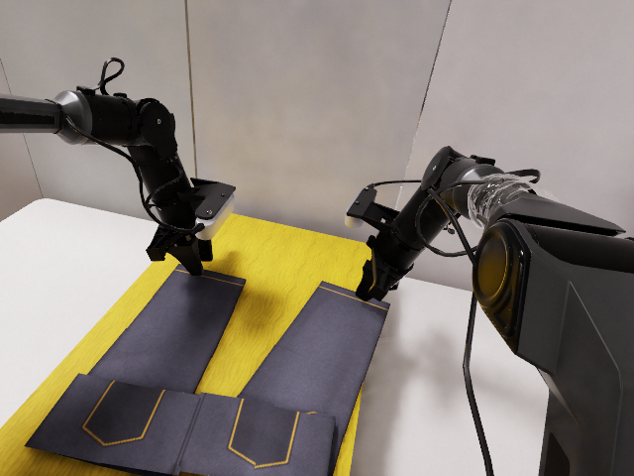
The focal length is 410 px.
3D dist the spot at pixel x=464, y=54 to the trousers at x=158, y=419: 25.3in
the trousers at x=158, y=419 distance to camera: 17.1in
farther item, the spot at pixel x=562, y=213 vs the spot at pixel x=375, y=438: the spot at pixel x=375, y=438
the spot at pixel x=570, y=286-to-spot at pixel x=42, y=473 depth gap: 7.1in
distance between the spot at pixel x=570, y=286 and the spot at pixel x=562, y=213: 3.4in
